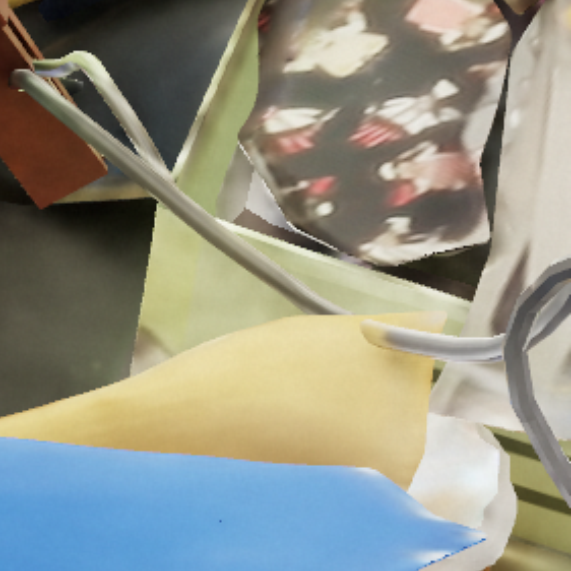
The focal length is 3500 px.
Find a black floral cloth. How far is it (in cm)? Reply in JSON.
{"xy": [401, 33], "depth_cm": 99.5}
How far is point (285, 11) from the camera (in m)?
1.008
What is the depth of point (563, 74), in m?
0.968
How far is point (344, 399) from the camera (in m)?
0.857
